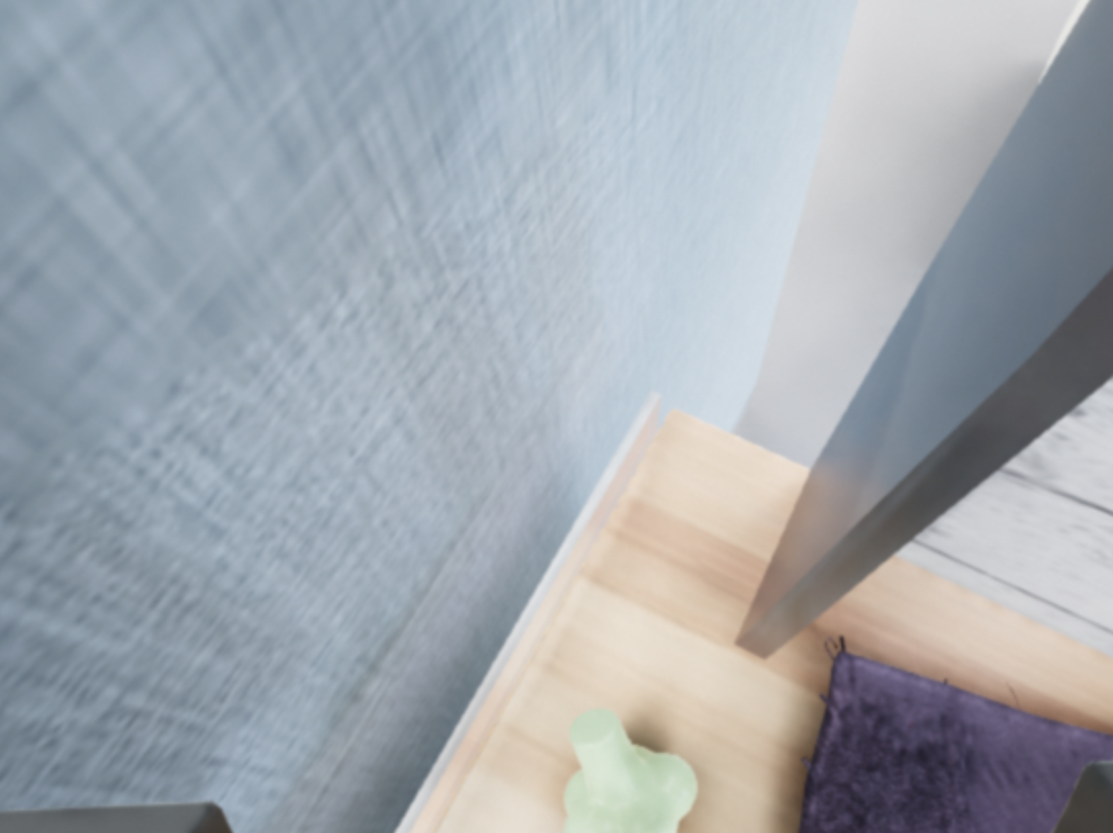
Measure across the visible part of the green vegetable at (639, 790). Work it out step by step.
Actual size ≈ 3.2 cm
Endpoints: (568, 784), (695, 796)
Size in the image = √((695 − 568)² + (796 − 784)²) = 128 px
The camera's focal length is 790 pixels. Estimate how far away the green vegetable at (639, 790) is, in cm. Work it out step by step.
Distance from the camera = focal length × actual size / size in the image = 790 × 3.2 / 128 = 19.8 cm
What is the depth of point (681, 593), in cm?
23.0
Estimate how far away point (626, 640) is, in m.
0.225
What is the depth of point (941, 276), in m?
0.137
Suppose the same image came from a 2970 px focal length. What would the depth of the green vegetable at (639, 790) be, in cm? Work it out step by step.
Distance from the camera = focal length × actual size / size in the image = 2970 × 3.2 / 128 = 74.2 cm
